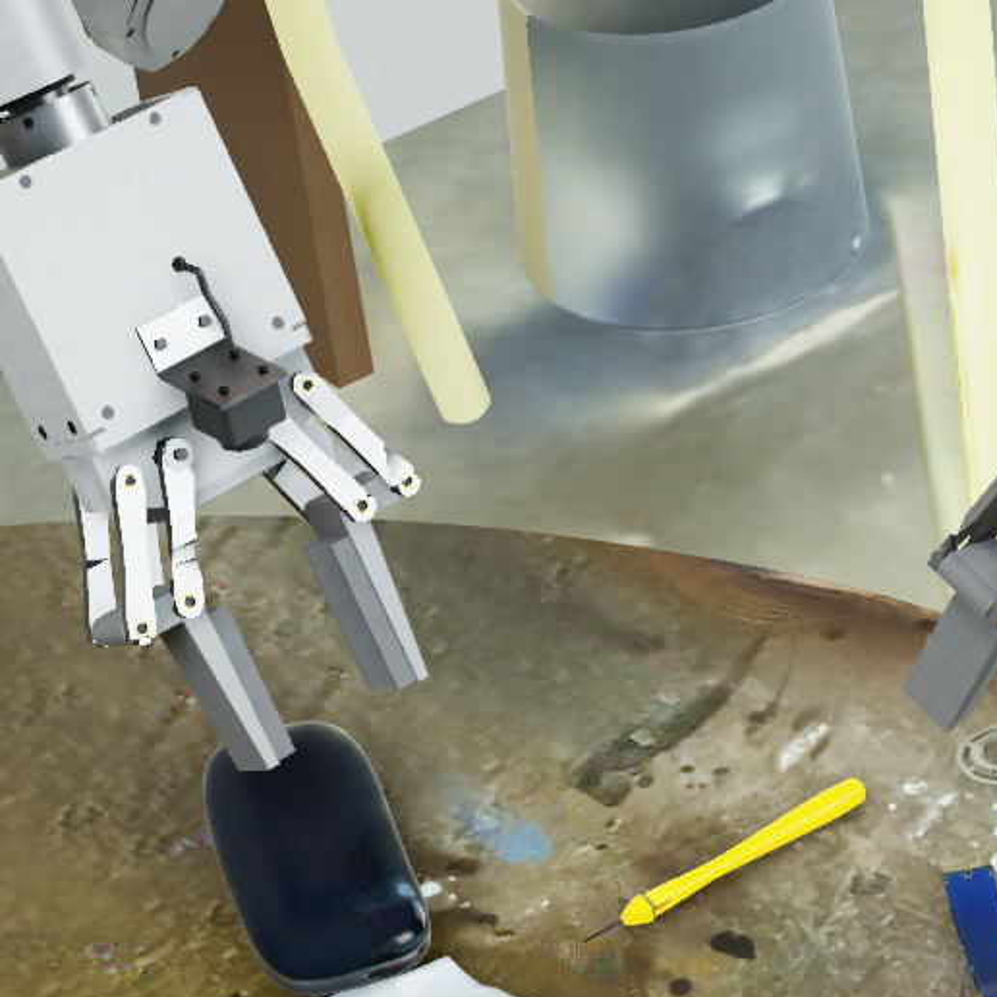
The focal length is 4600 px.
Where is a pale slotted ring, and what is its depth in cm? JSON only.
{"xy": [976, 754], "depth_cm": 162.0}
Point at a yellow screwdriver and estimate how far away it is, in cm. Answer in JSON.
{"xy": [789, 829], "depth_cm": 158.5}
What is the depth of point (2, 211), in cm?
148.1
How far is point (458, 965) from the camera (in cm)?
155.1
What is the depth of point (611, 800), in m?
1.618
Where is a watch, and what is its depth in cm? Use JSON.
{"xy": [986, 945], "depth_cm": 153.2}
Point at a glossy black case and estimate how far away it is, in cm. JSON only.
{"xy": [329, 924], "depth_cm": 152.7}
